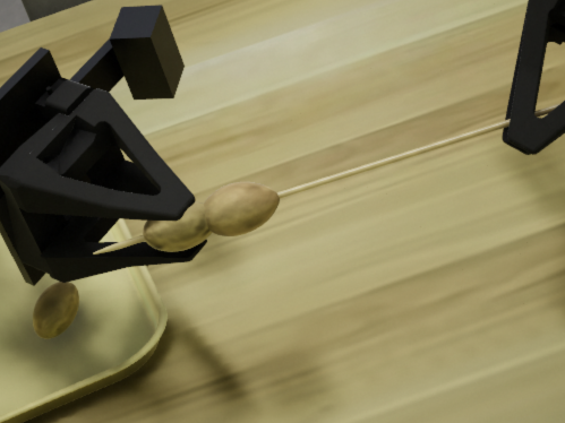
Operator: Which one is closer up, the surface at 433,25 or the surface at 9,122?
A) the surface at 9,122 B) the surface at 433,25
Robot: A
Operator: Less than 1.7 m between the lens and the surface at 484,417?
A) No B) Yes
Robot: B
Operator: Compute the depth of the thin wooden skewer at 390,160 in camera coordinates.
A) 0.463 m B) 0.787 m
Robot: B
